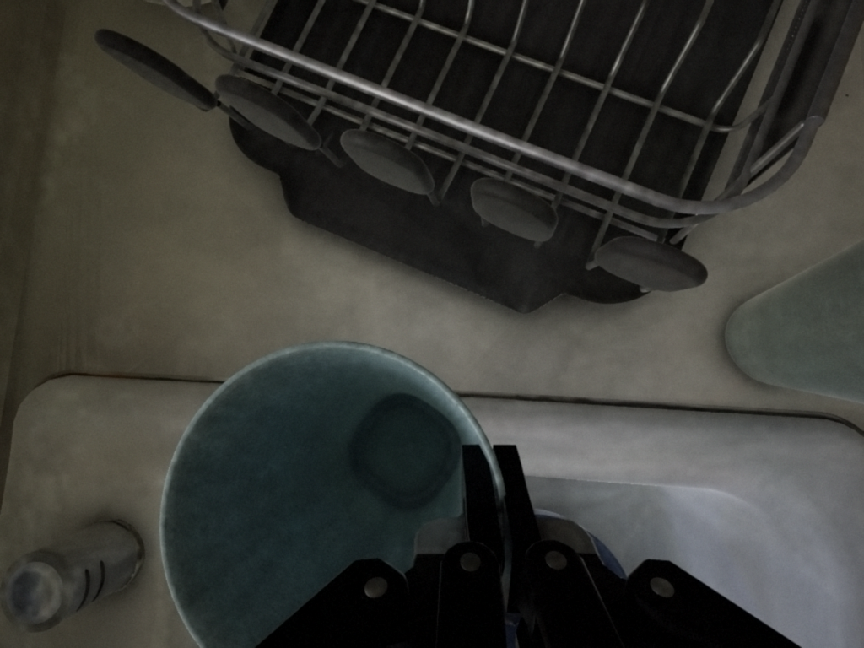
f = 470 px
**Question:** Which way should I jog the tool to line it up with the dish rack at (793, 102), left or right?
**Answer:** right

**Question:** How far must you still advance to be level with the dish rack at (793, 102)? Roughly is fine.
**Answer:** approximately 5 inches

